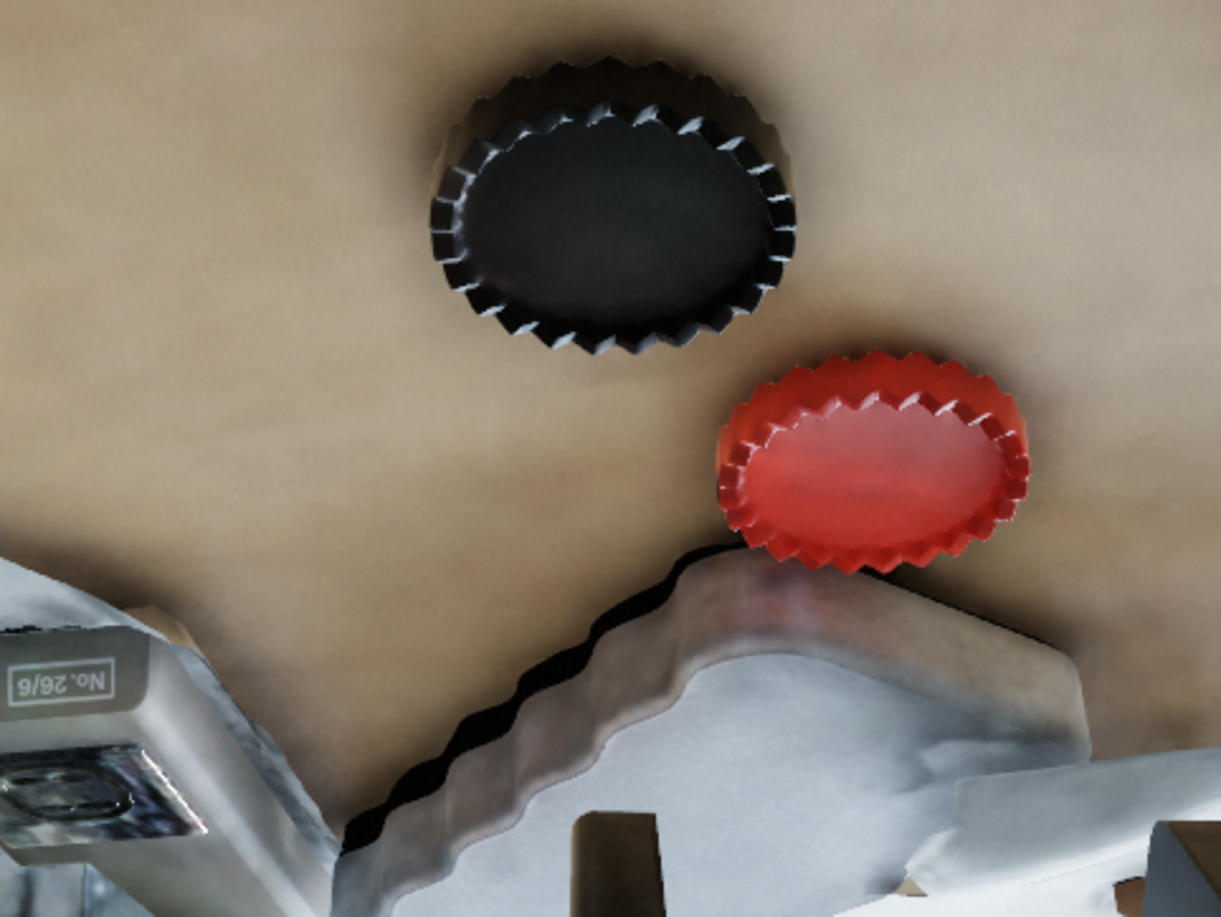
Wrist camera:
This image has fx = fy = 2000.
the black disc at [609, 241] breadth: 1.2 inches
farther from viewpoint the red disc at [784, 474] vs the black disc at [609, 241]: the red disc
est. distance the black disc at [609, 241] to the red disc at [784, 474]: 1.6 inches
